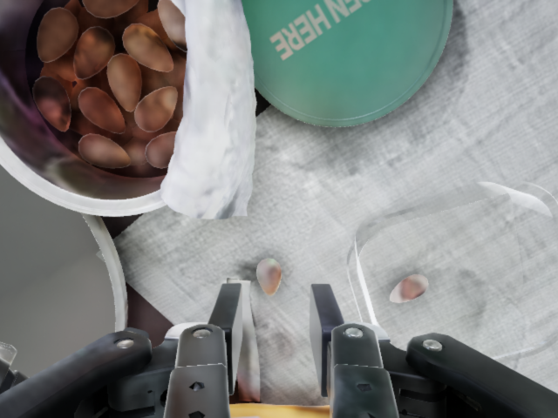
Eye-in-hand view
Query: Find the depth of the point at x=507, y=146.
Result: 20.5 centimeters.
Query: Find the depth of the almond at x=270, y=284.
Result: 21.8 centimeters.
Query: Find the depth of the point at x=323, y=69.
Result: 18.5 centimeters.
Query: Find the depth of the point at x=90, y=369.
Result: 9.8 centimeters.
